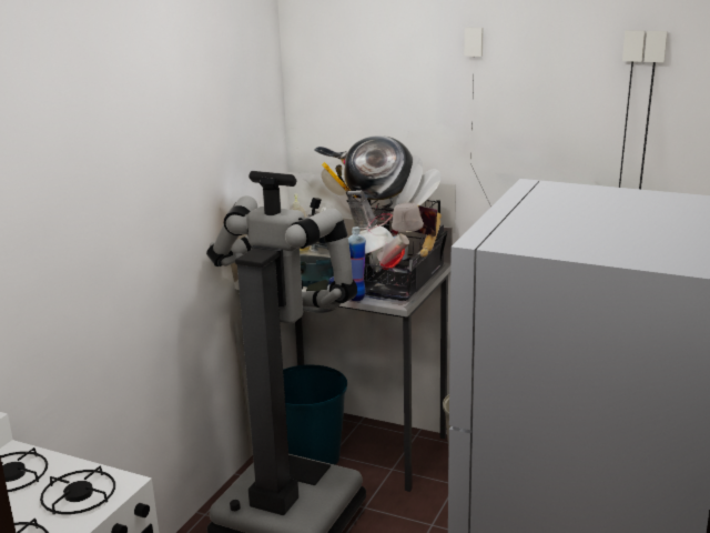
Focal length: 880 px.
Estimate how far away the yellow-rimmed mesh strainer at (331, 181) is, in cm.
354.7
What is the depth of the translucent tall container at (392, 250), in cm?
359.5
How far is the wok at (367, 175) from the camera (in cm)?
380.9
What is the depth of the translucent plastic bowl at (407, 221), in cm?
355.0
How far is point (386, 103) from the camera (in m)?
3.769
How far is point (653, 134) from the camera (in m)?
3.362
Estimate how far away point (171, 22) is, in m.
3.171
